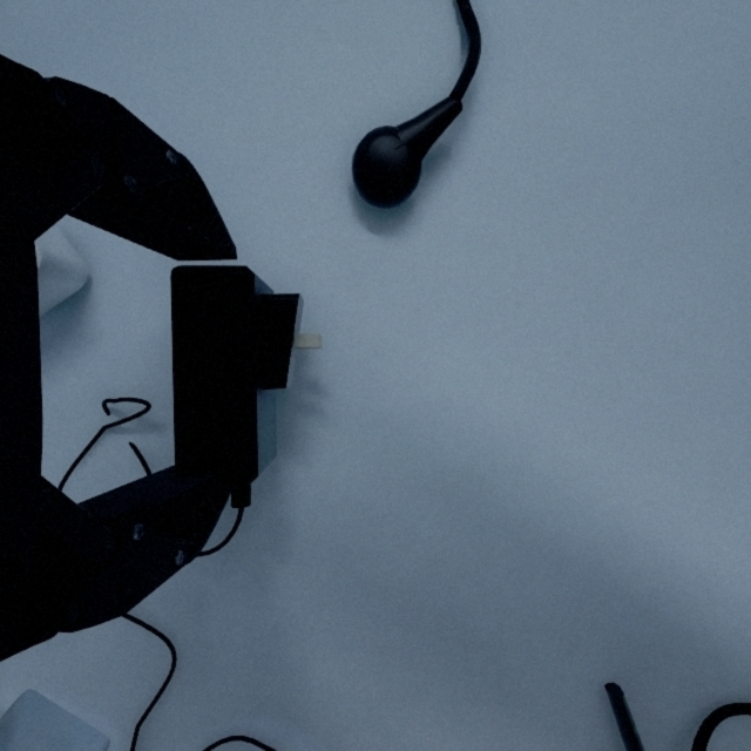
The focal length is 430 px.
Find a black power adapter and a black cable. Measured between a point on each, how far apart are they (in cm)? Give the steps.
Black power adapter: at (224, 390), depth ≈ 16.6 cm
Black cable: at (715, 717), depth ≈ 23.2 cm
Gap in the image plane ≈ 30.2 cm
Depth gap = 23.2 - 16.6 = 6.6 cm
Total distance = sqrt(gap in the image plane^2 + depth gap^2) = sqrt(30.2^2 + 6.6^2) = 30.9 cm
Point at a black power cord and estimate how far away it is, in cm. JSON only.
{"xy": [460, 90], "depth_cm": 20.1}
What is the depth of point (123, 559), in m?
0.111
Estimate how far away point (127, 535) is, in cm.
11.3
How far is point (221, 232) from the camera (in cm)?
16.4
